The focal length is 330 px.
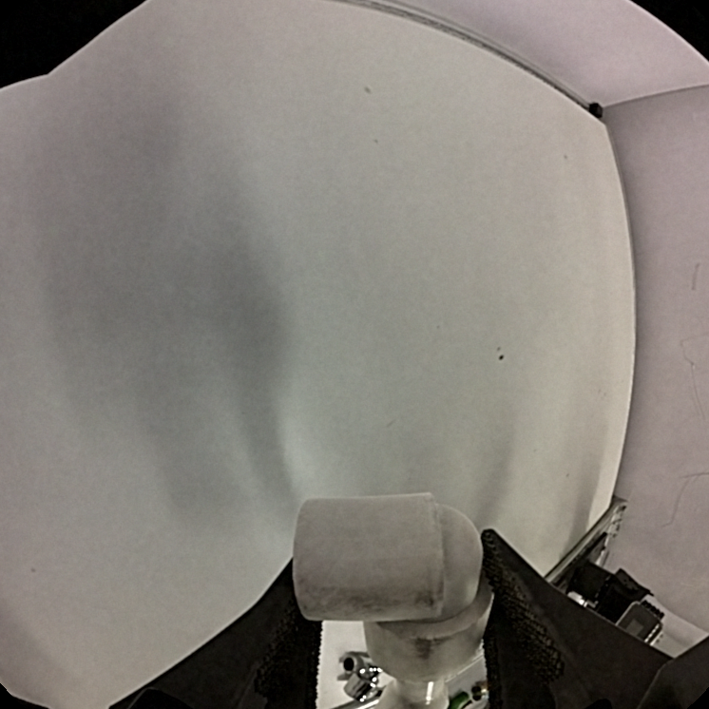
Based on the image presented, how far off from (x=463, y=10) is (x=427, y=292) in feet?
1.06

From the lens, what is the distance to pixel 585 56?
0.23 metres

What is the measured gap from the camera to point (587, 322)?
0.32m

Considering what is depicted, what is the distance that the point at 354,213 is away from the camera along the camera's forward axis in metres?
0.19

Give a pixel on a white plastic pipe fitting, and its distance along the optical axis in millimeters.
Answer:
[337,561], 60 millimeters

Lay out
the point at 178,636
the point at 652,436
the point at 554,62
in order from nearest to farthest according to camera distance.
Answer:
the point at 178,636, the point at 554,62, the point at 652,436

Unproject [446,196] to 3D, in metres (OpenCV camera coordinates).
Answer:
(0.065, -0.112, 0.213)

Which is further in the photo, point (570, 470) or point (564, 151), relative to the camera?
point (570, 470)

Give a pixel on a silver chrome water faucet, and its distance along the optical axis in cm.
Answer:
[363, 668], 22.1 cm

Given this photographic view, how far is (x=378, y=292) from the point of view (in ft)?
0.65

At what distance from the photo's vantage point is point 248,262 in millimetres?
164

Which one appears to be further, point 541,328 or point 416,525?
point 541,328

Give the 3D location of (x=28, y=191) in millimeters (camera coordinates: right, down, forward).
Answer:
(-174, -87, 102)

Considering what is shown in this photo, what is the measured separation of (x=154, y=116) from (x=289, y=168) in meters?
0.09

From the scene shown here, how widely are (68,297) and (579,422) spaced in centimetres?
48.7

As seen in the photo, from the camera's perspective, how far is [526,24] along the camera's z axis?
0.20 metres

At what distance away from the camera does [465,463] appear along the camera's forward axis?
0.25 meters

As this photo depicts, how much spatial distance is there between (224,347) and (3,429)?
147 millimetres

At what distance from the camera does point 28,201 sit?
0.336 ft
